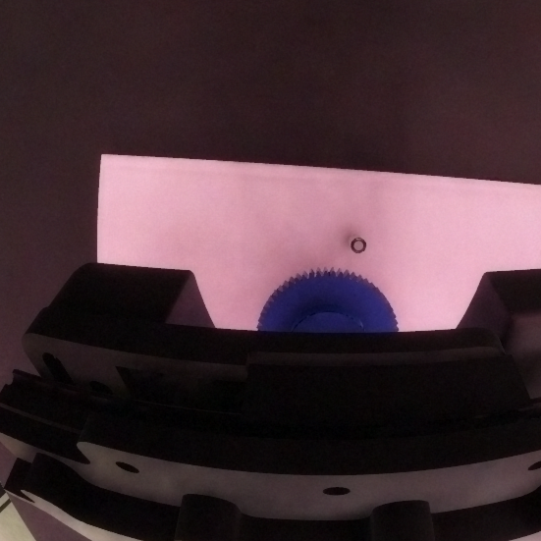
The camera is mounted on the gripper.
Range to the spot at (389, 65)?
The spot at (389, 65) sits about 0.188 meters away.
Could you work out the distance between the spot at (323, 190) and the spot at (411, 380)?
Close to 0.173 meters.
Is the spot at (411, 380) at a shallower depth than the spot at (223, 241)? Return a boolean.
True
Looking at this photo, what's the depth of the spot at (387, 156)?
Around 0.199 meters.
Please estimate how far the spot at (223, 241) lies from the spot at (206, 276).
About 0.023 meters apart.
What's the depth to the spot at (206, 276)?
Roughly 0.221 meters from the viewpoint.
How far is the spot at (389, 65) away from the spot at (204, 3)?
Close to 0.119 meters.
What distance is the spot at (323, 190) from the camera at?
About 0.202 meters.
